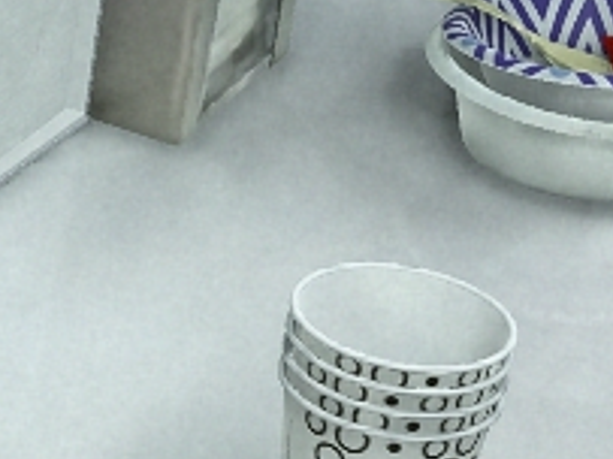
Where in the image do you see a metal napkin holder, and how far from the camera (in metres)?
(155, 46), 2.566 metres

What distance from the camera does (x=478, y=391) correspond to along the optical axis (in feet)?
6.897

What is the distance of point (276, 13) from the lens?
8.810ft

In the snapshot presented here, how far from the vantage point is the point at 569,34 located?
2.673 meters

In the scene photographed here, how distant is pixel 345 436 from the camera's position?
2105mm

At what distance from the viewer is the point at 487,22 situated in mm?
2645

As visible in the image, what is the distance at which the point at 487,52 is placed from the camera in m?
2.569
